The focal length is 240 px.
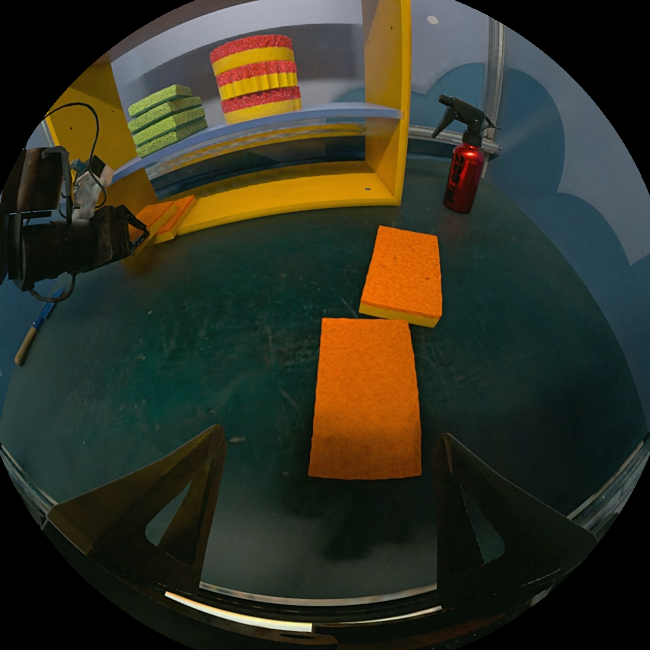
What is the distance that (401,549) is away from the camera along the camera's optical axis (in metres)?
0.100

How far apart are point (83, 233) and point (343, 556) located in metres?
0.368

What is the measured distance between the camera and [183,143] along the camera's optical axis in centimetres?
20.7

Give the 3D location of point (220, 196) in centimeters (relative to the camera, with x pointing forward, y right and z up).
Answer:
(36.3, -18.8, 23.0)

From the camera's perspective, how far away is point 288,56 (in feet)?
0.511

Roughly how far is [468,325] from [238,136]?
56.0 cm

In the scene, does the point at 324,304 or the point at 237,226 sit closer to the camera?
the point at 324,304

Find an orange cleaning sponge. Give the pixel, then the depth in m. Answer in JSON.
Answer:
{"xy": [387, 419], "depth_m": 0.136}

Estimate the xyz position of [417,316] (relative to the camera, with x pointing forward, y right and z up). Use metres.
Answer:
(0.187, 0.075, 0.007)

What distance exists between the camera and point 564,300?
20.0 centimetres

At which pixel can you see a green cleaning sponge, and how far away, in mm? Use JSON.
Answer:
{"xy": [191, 115], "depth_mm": 211}

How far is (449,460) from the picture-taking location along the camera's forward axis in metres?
0.076

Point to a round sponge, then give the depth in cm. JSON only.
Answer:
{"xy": [250, 83], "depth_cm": 16.1}

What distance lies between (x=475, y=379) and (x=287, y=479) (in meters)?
0.158

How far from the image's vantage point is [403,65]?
0.483 feet

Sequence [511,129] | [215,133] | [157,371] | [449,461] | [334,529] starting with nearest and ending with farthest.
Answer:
[449,461], [334,529], [157,371], [215,133], [511,129]

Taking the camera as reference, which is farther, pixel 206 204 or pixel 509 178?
pixel 509 178

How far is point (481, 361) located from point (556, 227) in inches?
16.59

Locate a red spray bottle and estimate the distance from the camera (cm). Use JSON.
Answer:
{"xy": [461, 174], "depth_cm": 25.5}

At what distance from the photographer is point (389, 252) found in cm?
22.4

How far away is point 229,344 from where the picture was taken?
0.199 meters
